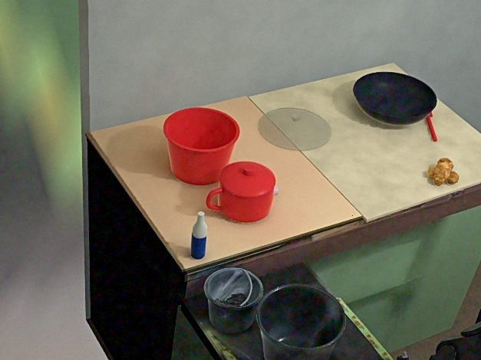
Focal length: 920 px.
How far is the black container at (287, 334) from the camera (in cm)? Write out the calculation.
True size ~ 23.1 cm
Edges: (257, 321), (345, 321)
Size in the image = 345 - 257 = 88 px
Depth = focal length * true size / size in the image = 920 * 23.1 / 88 = 241.5 cm
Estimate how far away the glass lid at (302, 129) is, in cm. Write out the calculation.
True size ~ 25.1 cm
Edges: (258, 129), (330, 129)
Size in the image = 330 - 258 = 72 px
Depth = focal length * true size / size in the image = 920 * 25.1 / 72 = 320.7 cm
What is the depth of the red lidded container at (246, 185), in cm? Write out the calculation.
True size ~ 18.7 cm
Edges: (230, 219), (258, 163)
Size in the image = sqrt((258 - 230)**2 + (219 - 163)**2) = 63 px
Depth = focal length * true size / size in the image = 920 * 18.7 / 63 = 273.1 cm
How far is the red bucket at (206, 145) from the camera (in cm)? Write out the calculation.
True size ~ 25.7 cm
Edges: (201, 107), (201, 185)
Size in the image = 185 - 107 = 78 px
Depth = focal length * true size / size in the image = 920 * 25.7 / 78 = 303.1 cm
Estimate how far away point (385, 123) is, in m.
3.225
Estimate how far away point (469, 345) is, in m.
2.192
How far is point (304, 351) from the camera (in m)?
2.299
